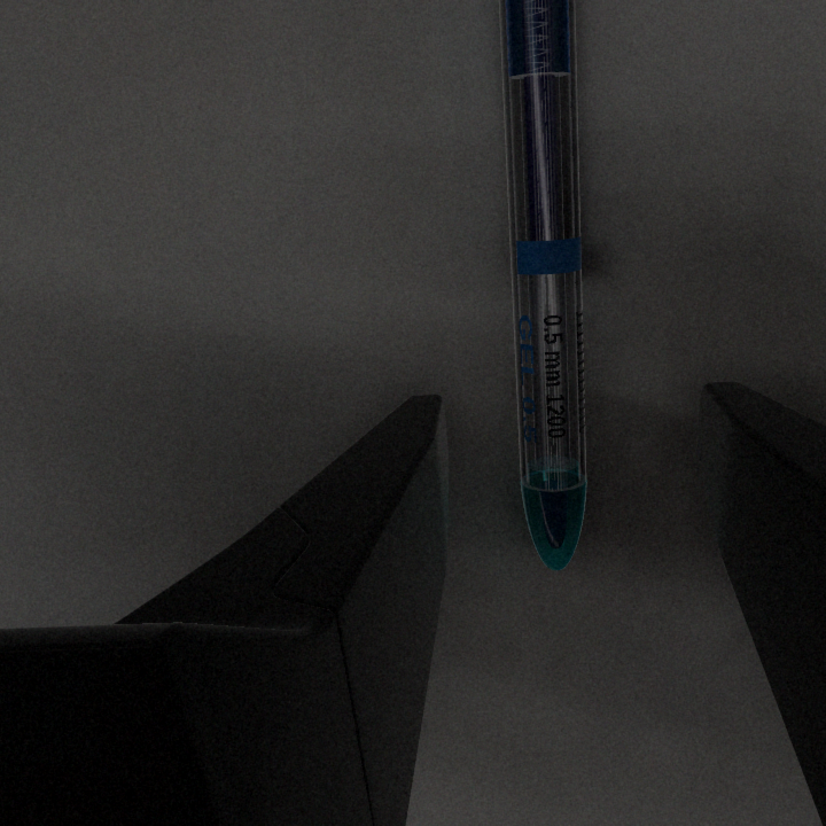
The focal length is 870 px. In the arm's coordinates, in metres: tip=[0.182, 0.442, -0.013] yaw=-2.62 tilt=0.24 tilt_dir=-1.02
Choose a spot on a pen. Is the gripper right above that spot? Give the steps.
Pen: at (538, 191)
Where the gripper would land: (563, 399)
Gap right in the image ≈ -0.003 m
Gap up in the image ≈ 0.029 m
Image right, in the arm's axes = (cos(yaw), sin(yaw)) = (cos(-2.62), sin(-2.62)) = (-0.867, -0.498)
Image up, in the arm's axes = (-sin(yaw), cos(yaw)) = (0.498, -0.867)
Move = gap right * image right + gap up * image up = -0.003 * (-0.867, -0.498) + 0.029 * (0.498, -0.867) = (0.017, -0.024) m
Goal = tip + move = (0.182, 0.442) + (0.017, -0.024) = (0.199, 0.418) m
Length of the move = sqrt(0.017^2 + (-0.024)^2) = 0.029 m
Lined up (within 0.02 m)? 0.029 >= 0.02, so no
